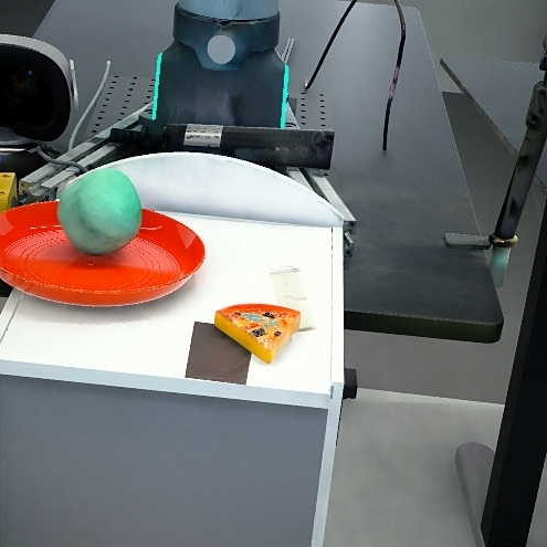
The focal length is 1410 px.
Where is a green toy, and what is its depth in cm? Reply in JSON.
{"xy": [112, 212], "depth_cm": 110.5}
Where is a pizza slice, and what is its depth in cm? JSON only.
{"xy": [261, 327], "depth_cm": 102.3}
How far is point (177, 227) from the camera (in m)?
1.171
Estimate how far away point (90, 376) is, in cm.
98.6
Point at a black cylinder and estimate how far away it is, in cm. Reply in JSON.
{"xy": [266, 148], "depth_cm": 151.7}
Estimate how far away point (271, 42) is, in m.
1.543
